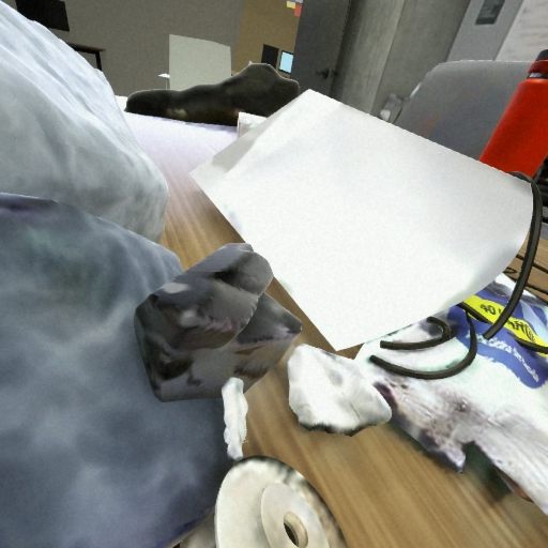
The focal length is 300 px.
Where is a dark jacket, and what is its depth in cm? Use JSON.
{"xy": [258, 100], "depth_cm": 87.6}
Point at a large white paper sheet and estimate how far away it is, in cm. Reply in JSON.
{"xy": [354, 265], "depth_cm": 23.1}
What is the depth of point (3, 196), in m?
0.096
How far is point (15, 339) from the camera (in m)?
0.082
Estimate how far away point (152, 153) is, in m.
0.595
